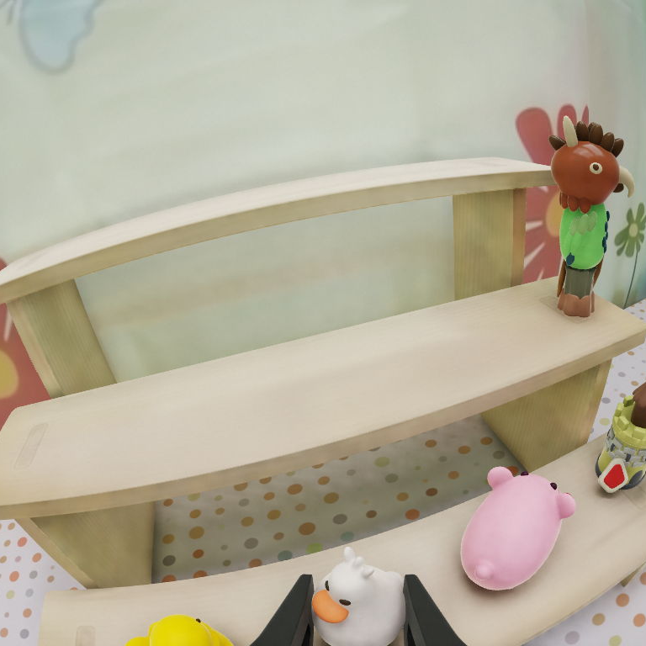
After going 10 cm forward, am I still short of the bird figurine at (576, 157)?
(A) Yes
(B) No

(B) No

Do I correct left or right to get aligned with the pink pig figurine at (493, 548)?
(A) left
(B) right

(B) right

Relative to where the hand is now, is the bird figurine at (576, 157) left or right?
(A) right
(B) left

(A) right

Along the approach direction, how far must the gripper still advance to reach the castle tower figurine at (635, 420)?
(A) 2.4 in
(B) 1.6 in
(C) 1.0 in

(B) 1.6 in

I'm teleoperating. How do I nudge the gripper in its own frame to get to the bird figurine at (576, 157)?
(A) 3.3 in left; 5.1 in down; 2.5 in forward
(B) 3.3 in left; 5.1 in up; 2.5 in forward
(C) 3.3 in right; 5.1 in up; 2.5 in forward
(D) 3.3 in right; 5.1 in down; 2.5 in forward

(C) 3.3 in right; 5.1 in up; 2.5 in forward

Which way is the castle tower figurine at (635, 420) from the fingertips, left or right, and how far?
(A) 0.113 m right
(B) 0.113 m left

(A) 0.113 m right

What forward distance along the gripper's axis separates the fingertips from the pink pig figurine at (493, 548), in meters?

0.006 m

